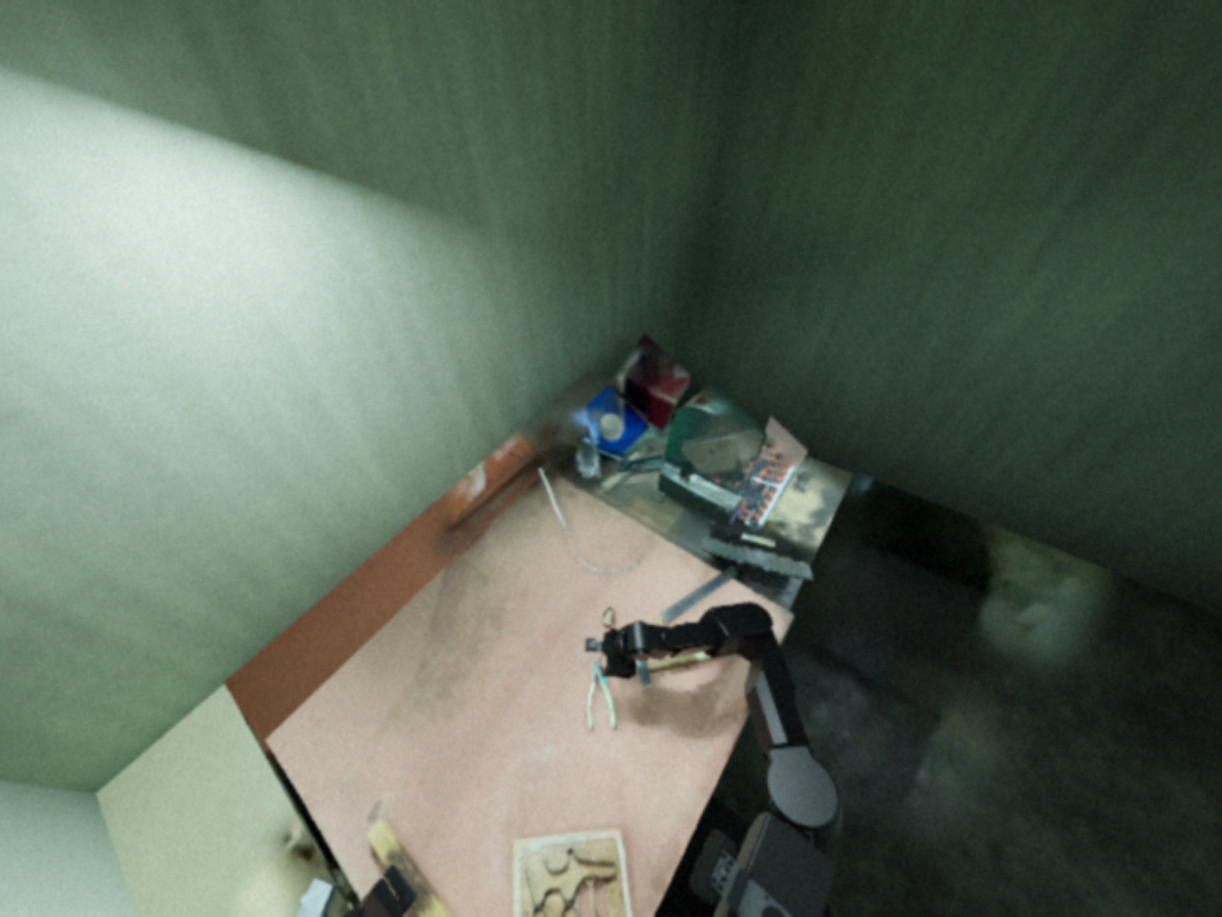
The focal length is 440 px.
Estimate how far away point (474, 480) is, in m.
1.786
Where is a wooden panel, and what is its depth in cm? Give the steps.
Pixel: (560, 870)
Endpoints: (514, 872), (628, 872)
Size in the image = 628 − 514 = 114 px
Real size ≈ 24.2 cm
Depth = focal length × real size / size in the image = 440 × 24.2 / 114 = 93.4 cm
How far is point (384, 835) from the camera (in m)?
0.966
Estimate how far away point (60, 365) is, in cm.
78.4
